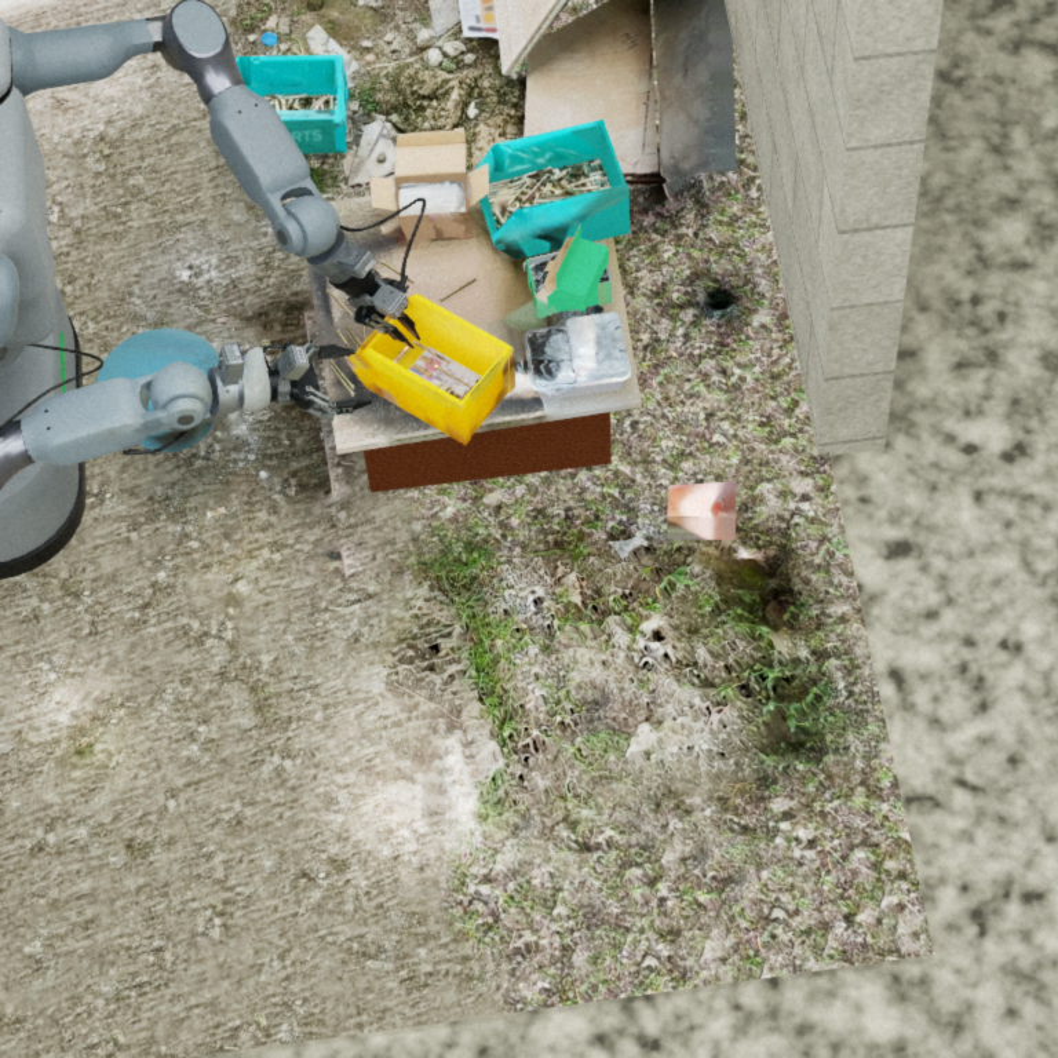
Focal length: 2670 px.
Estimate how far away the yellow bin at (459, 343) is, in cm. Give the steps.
Physical size ~ 17.8 cm
Opposite edges: (409, 411), (462, 319)
Size in the image = sqrt((462 - 409)**2 + (411 - 319)**2) = 106 px
Distance from the camera = focal length * physical size / size in the image = 2670 * 17.8 / 106 = 448.4 cm
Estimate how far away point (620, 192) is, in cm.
454.6
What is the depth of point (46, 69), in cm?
414.7
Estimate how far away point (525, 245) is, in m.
4.59
